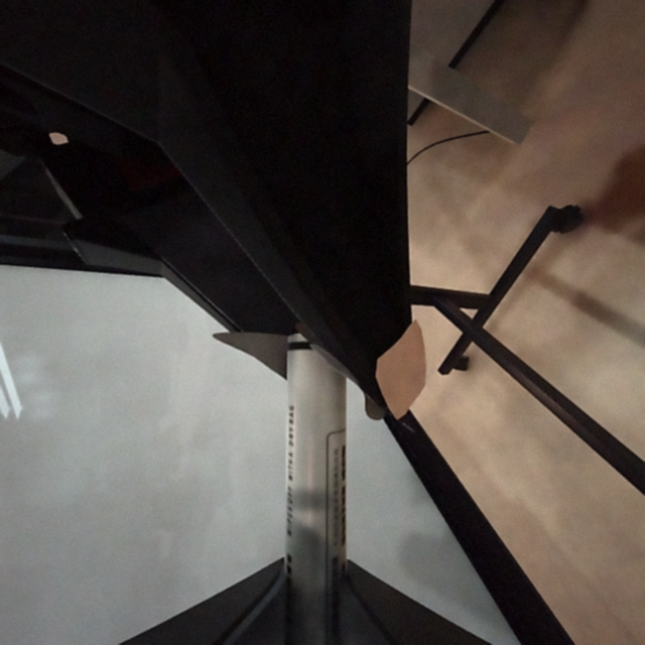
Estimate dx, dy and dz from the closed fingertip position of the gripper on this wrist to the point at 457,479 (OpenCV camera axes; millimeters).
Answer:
(115, 65, 175)

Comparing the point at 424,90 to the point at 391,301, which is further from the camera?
the point at 424,90

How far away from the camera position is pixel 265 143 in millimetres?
48

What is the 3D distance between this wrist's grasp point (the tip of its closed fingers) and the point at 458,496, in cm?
23.0

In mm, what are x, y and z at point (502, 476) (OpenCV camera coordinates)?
(522, 446, 875)

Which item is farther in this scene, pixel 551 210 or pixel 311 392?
pixel 551 210

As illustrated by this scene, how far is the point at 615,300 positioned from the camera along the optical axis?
0.663 metres

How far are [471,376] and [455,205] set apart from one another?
0.567 m

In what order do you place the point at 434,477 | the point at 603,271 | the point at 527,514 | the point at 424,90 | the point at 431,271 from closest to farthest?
1. the point at 434,477
2. the point at 424,90
3. the point at 603,271
4. the point at 527,514
5. the point at 431,271

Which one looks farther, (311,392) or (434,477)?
(434,477)

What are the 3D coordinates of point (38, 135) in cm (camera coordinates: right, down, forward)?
(-6.9, -4.6, 7.4)

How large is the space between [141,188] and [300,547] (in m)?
0.101

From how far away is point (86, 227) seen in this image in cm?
7.9

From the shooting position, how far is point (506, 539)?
0.866 meters

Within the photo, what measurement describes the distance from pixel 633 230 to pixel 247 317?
895 millimetres

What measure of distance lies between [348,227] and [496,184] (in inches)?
41.30

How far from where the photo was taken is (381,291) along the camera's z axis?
2.41 inches

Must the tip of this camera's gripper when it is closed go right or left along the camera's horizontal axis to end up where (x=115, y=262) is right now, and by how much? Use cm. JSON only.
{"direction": "left", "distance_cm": 6.1}

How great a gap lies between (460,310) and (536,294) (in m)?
0.299

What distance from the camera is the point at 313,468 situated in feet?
0.224

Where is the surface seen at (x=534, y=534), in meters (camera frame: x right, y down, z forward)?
(0.564, 0.564, 0.802)

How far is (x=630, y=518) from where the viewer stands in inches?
25.29

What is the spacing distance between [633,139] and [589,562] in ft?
3.116

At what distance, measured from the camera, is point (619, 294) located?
65.7cm

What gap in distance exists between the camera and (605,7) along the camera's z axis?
67.7 centimetres

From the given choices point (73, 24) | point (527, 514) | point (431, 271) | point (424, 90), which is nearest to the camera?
point (73, 24)

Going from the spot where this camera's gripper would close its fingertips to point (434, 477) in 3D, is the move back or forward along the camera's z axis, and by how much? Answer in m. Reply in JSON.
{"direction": "forward", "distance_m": 0.205}
